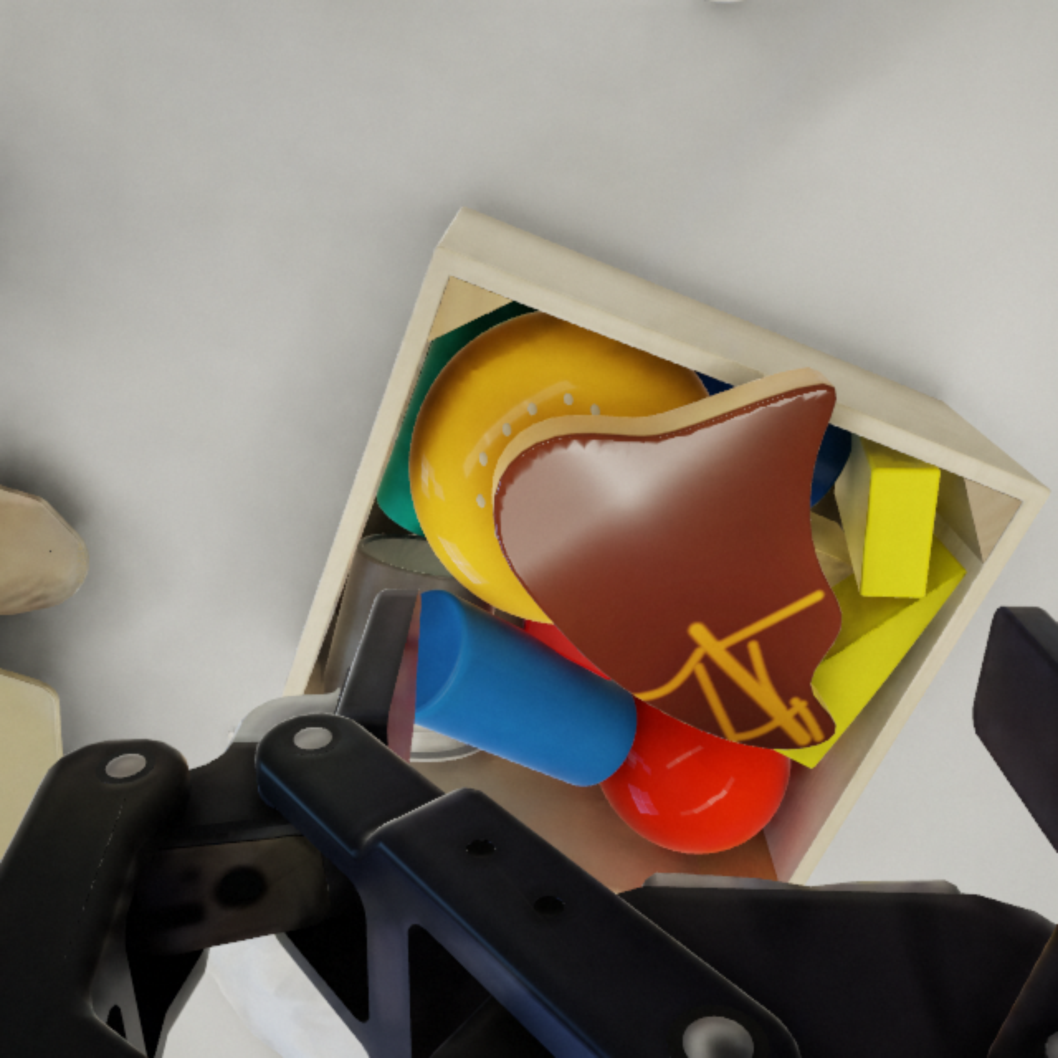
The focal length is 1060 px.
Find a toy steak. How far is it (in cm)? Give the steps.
Pixel: (633, 577)
Opposite edges: (507, 565), (818, 558)
Span in pixels = √((818 - 507)² + (565 - 558)²) = 311 px
Real span ≈ 6.0 cm
Depth = focal length · real span / span in pixels = 1060 · 6.0 / 311 = 20.5 cm
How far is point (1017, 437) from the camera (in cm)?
27.1
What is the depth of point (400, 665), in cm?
13.3
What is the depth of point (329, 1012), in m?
0.34
